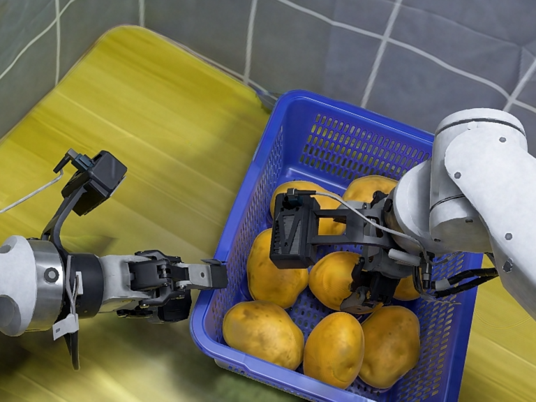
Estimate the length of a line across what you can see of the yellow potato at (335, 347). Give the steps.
Physical span: about 5.7 cm
Endpoints: (308, 337), (362, 357)
Span in pixels = sqrt((362 - 308)^2 + (357 - 337)^2) = 58 px
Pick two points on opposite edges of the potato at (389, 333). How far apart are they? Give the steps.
Physical span: about 8.7 cm
Endpoints: (387, 387), (391, 305)
Span in pixels = sqrt((391 - 387)^2 + (387 - 305)^2) = 82 px
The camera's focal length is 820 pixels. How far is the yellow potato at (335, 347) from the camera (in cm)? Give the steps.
Distance = focal length * physical span / span in pixels = 820 * 5.7 / 58 = 80.6 cm
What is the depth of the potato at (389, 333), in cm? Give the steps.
Distance = focal length * physical span / span in pixels = 820 * 8.7 / 82 = 87.0 cm
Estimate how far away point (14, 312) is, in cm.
64.0
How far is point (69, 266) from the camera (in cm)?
67.0
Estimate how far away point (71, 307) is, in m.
0.64
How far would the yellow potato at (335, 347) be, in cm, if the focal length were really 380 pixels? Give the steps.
Distance = focal length * physical span / span in pixels = 380 * 5.7 / 58 = 37.3 cm
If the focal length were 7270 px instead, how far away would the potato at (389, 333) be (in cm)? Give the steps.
Distance = focal length * physical span / span in pixels = 7270 * 8.7 / 82 = 771.3 cm
